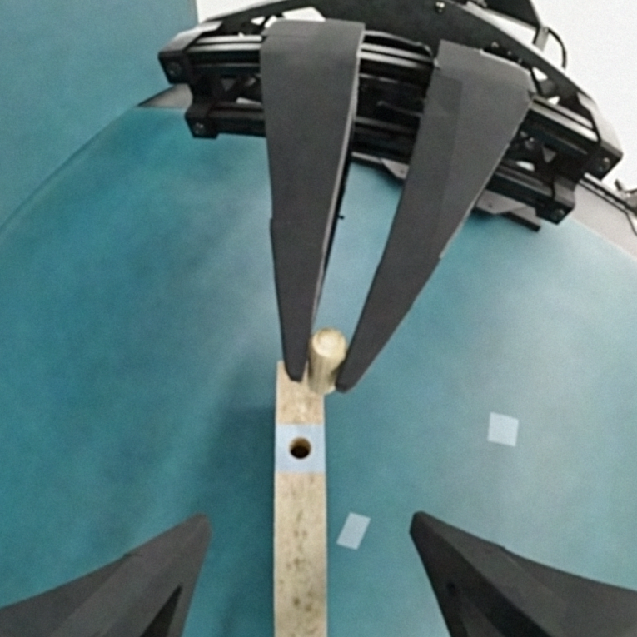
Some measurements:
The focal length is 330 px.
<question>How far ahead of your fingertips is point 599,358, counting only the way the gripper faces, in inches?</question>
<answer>4.0 inches</answer>
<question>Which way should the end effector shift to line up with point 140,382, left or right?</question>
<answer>left</answer>
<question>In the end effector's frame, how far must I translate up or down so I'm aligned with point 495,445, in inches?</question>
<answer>0.9 inches down</answer>
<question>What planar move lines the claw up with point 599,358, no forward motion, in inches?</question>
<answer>9.1 inches to the right, 0.4 inches up</answer>
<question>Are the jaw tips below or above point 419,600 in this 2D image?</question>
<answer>above</answer>
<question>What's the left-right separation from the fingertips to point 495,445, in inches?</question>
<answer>4.2 inches to the right</answer>
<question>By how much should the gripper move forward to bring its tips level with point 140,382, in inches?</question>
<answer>3.7 inches</answer>
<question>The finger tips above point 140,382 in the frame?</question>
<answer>no</answer>
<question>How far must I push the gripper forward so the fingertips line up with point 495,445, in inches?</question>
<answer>2.6 inches</answer>
